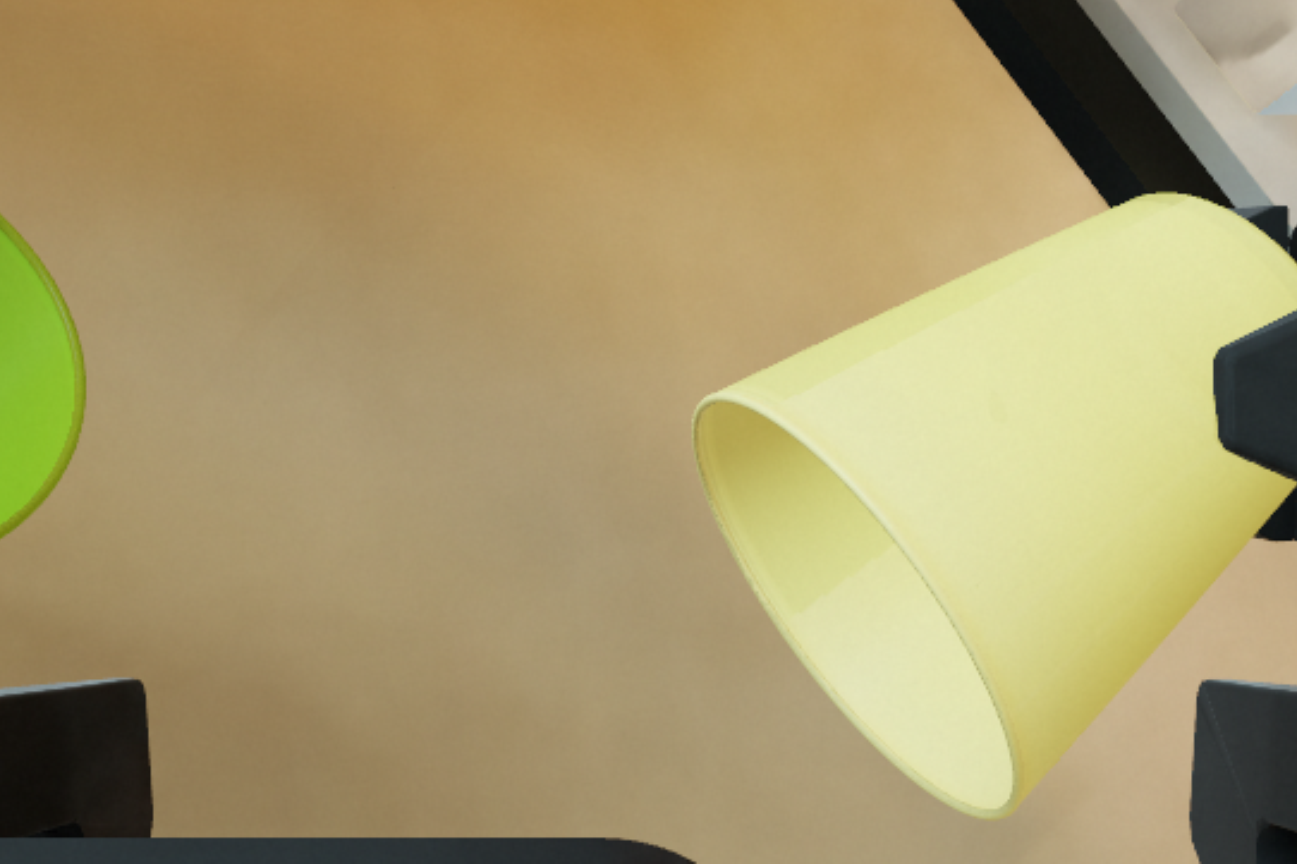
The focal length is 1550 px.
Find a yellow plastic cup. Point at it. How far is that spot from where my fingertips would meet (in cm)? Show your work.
Where the fingertips would meet: pixel (670, 753), depth ≈ 13.3 cm
Yellow plastic cup: pixel (967, 503), depth ≈ 20.9 cm
Ahead = object depth - fingertip depth = 20.9 - 13.3 = 7.6 cm
Right of the fingertips ≈ 4.0 cm
Down from the fingertips ≈ -1.1 cm
Straight-line distance = √(ahead² + right² + down²) = √(7.6² + 4.0² + (-1.1)²) = 8.7 cm
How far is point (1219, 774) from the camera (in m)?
0.126
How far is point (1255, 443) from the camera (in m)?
0.226
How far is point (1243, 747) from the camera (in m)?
0.120
